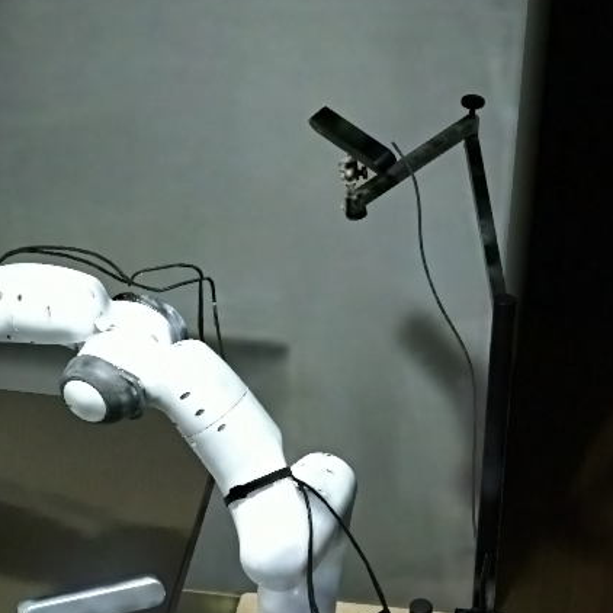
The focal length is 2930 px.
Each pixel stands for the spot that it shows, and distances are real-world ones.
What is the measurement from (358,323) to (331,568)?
146.1 cm

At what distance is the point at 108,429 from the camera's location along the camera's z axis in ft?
15.765

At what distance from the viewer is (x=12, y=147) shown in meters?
5.406

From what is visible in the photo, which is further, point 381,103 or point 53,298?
point 381,103

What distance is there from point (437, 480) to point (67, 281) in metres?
1.787

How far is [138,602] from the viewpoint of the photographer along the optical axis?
3478mm

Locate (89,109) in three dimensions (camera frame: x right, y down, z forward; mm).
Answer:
(-395, -358, 5346)

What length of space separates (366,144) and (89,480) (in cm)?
76.3

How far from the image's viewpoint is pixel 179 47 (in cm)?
526.0

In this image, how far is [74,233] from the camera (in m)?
5.478

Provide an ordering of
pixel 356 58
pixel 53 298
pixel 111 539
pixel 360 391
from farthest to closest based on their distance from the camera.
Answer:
pixel 360 391, pixel 356 58, pixel 111 539, pixel 53 298

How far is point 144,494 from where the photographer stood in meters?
4.643

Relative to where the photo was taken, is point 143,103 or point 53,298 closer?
point 53,298

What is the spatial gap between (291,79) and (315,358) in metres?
0.578

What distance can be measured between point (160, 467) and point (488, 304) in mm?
954

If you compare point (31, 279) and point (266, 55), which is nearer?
point (31, 279)

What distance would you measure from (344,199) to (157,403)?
1.905ft

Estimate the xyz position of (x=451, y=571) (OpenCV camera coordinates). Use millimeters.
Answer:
(283, 519, 5736)

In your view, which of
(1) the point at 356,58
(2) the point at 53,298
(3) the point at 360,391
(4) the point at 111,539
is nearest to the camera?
(2) the point at 53,298

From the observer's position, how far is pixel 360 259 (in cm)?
542.1

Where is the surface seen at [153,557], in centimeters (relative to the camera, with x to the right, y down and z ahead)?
(-23.5, 38.4, 449.6)

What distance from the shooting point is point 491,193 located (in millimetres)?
5318

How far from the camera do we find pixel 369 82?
5.242m
